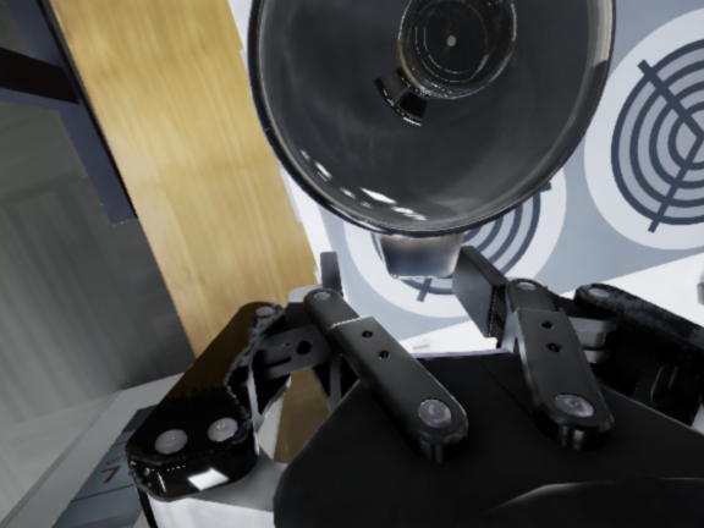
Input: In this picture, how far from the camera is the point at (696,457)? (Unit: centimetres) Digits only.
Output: 7.2
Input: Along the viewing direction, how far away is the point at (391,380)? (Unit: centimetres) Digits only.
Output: 7.9
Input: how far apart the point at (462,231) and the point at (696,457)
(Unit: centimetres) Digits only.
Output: 9.3
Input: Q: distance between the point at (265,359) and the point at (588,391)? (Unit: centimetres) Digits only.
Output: 8.0
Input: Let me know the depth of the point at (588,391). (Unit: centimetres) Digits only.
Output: 7.8
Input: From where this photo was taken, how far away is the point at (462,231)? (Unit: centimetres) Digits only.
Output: 15.1
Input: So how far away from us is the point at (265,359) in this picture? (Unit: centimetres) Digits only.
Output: 11.6
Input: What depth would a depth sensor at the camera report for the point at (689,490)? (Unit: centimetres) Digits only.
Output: 3.7
